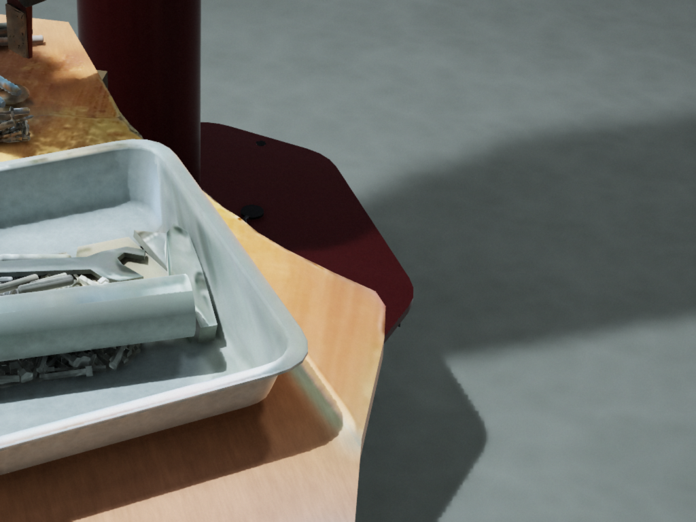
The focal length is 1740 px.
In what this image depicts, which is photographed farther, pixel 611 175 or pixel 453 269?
pixel 611 175

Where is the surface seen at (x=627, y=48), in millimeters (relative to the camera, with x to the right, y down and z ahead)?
(488, -370, 3035)

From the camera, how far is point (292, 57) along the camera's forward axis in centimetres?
294.4

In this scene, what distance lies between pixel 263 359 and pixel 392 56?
1931 mm

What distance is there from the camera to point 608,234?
2.538 metres

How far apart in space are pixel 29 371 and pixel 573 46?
82.48 inches

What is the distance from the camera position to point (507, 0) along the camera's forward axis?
317.0 cm

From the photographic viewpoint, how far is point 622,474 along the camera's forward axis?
2101 millimetres

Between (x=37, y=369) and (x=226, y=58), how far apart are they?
74.90 inches

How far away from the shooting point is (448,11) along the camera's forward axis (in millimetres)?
3121

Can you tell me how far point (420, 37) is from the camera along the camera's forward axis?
9.945ft

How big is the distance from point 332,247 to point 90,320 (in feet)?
3.261

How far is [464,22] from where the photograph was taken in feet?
10.124

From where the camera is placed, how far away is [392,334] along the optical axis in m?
2.310

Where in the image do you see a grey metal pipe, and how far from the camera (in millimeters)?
(53,310), 1057 millimeters

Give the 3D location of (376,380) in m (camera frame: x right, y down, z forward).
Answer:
(0.018, 0.076, 1.107)

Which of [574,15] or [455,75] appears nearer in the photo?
[455,75]

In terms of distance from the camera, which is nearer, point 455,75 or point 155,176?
point 155,176
